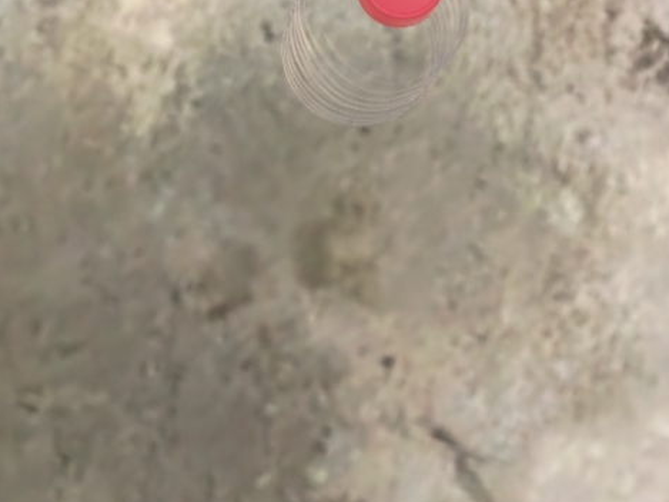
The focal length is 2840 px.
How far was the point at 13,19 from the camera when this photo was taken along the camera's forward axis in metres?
1.144

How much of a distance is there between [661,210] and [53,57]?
254mm

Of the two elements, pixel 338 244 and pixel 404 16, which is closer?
pixel 404 16

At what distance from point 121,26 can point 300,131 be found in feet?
0.274

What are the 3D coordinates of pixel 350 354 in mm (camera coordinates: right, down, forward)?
(6, 42, 1145)

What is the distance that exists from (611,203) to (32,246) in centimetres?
23.5

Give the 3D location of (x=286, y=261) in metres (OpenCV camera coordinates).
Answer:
(-0.020, 0.004, 1.146)

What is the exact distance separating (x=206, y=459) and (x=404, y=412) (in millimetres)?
82

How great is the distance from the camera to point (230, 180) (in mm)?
1147

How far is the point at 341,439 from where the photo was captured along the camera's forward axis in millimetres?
1144

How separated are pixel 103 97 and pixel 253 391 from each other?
5.23 inches

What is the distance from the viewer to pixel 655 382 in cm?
115.2

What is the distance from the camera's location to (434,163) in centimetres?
115.2

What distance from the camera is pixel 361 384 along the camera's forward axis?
114.5 cm

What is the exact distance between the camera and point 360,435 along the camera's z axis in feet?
3.753

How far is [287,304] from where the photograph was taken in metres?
1.145

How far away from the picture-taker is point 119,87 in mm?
1146

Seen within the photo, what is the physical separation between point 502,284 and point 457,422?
0.059 meters

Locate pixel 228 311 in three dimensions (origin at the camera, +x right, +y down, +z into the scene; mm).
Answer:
(-42, 24, 1144)

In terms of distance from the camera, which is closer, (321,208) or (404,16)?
(404,16)

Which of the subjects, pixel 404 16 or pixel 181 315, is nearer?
pixel 404 16
